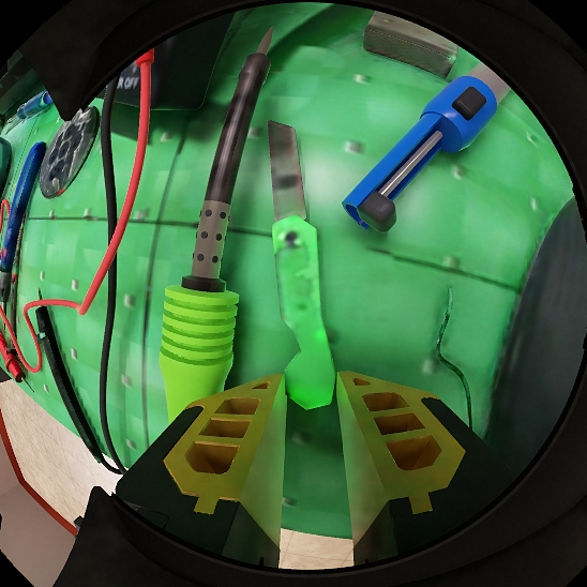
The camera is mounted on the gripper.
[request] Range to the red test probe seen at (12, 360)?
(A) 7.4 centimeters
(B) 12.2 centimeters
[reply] B
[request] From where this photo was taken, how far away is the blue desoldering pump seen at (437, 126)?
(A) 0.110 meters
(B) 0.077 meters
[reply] B
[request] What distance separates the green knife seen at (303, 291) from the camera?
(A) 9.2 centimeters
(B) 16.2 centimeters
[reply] A
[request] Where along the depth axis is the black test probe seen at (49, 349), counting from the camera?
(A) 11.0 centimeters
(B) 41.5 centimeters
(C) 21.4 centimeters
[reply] A
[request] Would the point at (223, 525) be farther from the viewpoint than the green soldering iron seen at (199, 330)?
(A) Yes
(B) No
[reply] B
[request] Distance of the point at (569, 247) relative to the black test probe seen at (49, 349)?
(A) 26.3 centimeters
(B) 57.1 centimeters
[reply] A
